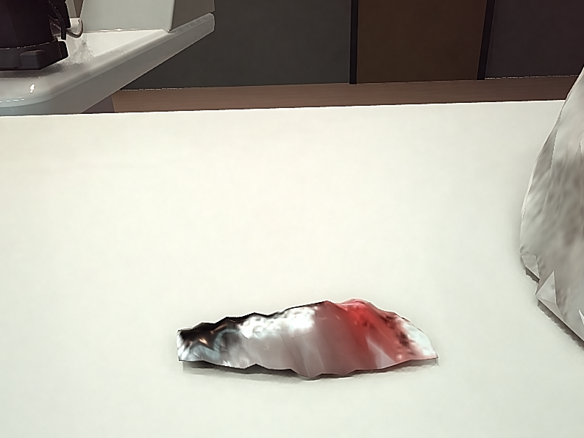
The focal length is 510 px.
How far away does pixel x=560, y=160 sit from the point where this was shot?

roughly 0.152 m

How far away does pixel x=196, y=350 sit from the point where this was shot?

roughly 0.115 m

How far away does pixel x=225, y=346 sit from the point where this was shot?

roughly 0.115 m

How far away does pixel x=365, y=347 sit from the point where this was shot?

roughly 0.116 m

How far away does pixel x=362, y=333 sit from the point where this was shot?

roughly 0.118 m

